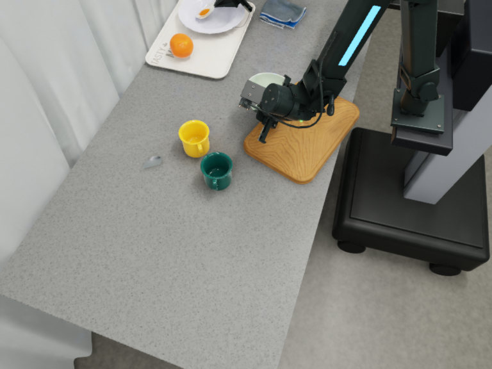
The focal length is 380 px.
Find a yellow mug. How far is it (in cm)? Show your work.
Position in the image: (195, 148)
Opposite edges: (194, 120), (194, 157)
Apparent size = 157 − 120 = 37 px
Actual size ≈ 9.8 cm
Distance from the camera = focal length × actual size / apparent size = 380 × 9.8 / 37 = 100.6 cm
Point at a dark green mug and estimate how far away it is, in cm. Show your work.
Position in the image: (210, 166)
Opposite edges: (216, 151), (216, 190)
Apparent size = 190 − 151 = 39 px
Actual size ≈ 9.9 cm
Distance from the camera = focal length × actual size / apparent size = 380 × 9.9 / 39 = 96.5 cm
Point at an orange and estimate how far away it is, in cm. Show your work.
Position in the image: (177, 45)
Opposite edges: (181, 33), (181, 58)
Apparent size = 58 − 33 = 25 px
Actual size ≈ 7.4 cm
Distance from the camera = focal length × actual size / apparent size = 380 × 7.4 / 25 = 112.5 cm
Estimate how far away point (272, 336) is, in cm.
79.9
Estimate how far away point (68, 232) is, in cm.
92.0
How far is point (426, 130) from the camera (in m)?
0.895
